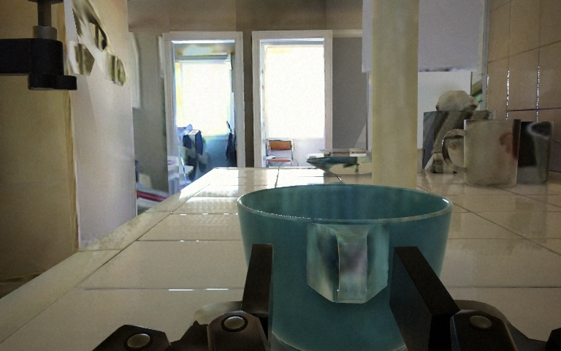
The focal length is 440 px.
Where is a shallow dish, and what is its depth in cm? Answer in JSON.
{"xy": [344, 168], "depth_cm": 83.9}
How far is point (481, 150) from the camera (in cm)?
68.0
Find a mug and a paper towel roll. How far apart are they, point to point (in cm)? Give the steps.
Mug: at (493, 137), depth ~ 66.9 cm
Paper towel roll: at (388, 158), depth ~ 55.9 cm
Gap across the image ~ 18.9 cm
Depth gap = 66.9 - 55.9 = 11.0 cm
Distance = sqrt(gap across the image**2 + depth gap**2) = sqrt(18.9**2 + 11.0**2) = 21.9 cm
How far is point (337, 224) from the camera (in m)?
0.158
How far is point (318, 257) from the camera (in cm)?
16.2
